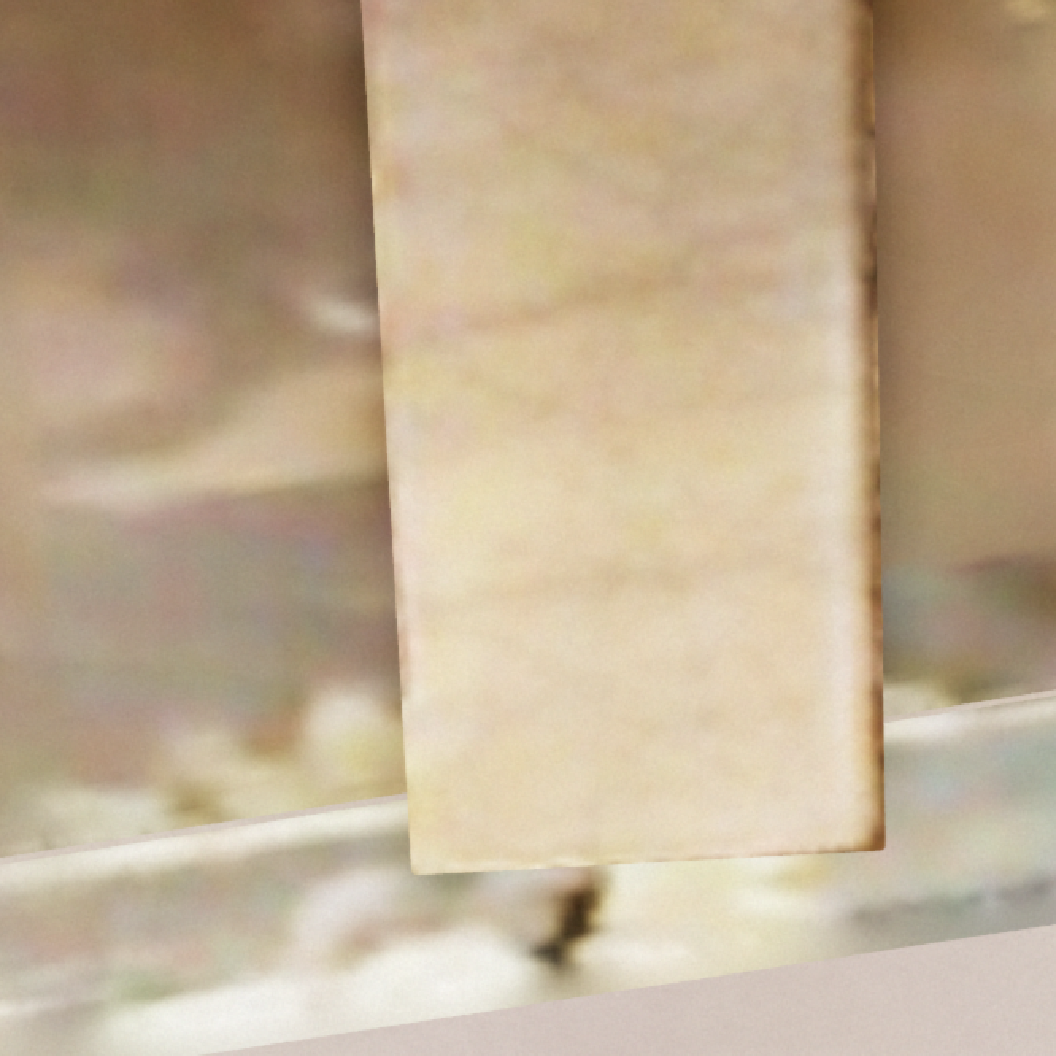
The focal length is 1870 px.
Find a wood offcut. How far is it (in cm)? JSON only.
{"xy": [605, 207], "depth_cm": 19.6}
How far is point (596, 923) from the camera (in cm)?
24.2
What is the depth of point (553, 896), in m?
0.24
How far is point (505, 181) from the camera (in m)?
0.20
